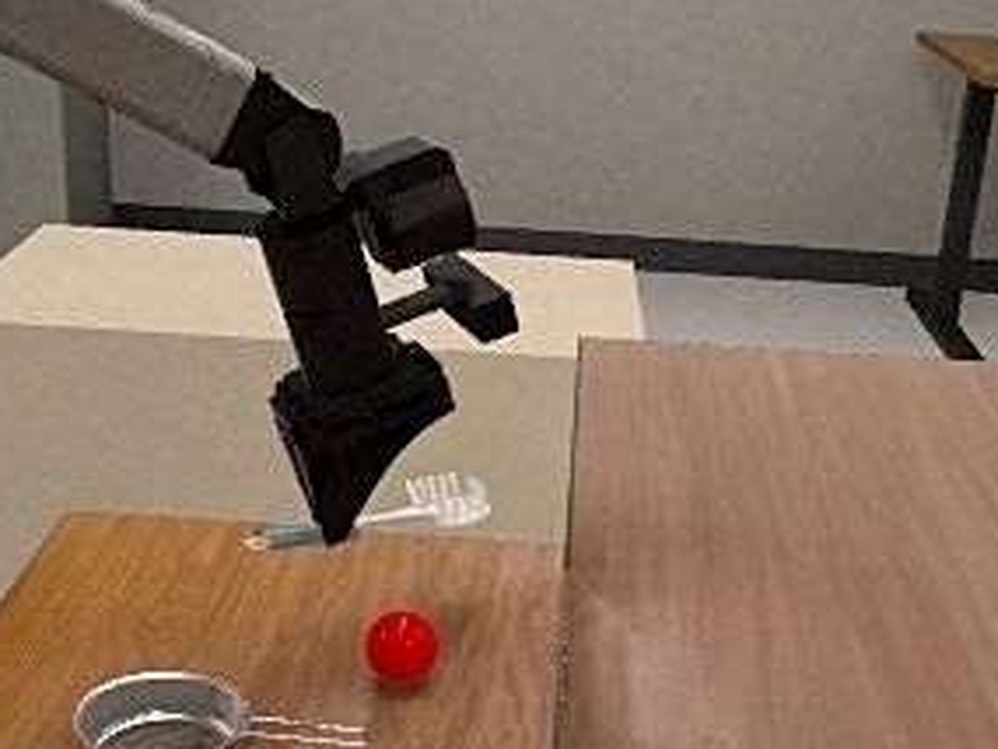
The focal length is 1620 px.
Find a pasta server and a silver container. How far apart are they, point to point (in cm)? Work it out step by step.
Pasta server: at (460, 512), depth ≈ 106.2 cm
Silver container: at (180, 719), depth ≈ 94.8 cm
Difference across the image ≈ 19.7 cm
Depth difference = 106.2 − 94.8 = 11.4 cm
Total distance = √(difference across the image² + depth difference²) = √(19.7² + 11.4²) = 22.8 cm
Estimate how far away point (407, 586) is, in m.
1.130
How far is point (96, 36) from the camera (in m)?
0.830
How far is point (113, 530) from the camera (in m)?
1.181
